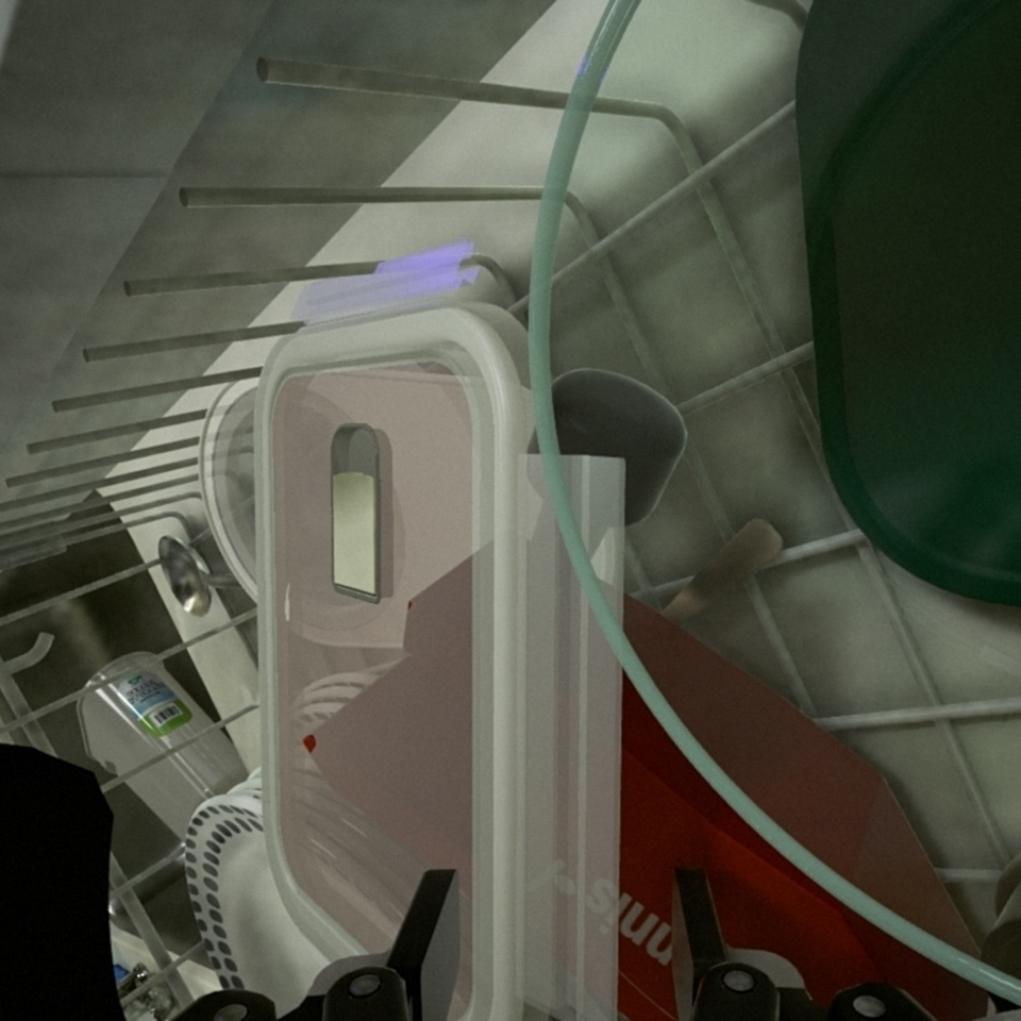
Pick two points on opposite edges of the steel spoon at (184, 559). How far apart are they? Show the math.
True span ≈ 3.9 cm
Endpoints: (167, 535), (212, 596)
Span in pixels = √((212 − 167)² + (596 − 535)²) = 76 px
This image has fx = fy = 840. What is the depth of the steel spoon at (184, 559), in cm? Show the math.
Distance from the camera = focal length × true span ÷ span in pixels = 840 × 3.9 ÷ 76 = 43.1 cm
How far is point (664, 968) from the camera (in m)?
0.202
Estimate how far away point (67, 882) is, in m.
0.014
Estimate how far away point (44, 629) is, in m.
1.068
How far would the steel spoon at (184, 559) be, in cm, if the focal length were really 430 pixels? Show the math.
Distance from the camera = focal length × true span ÷ span in pixels = 430 × 3.9 ÷ 76 = 22.1 cm
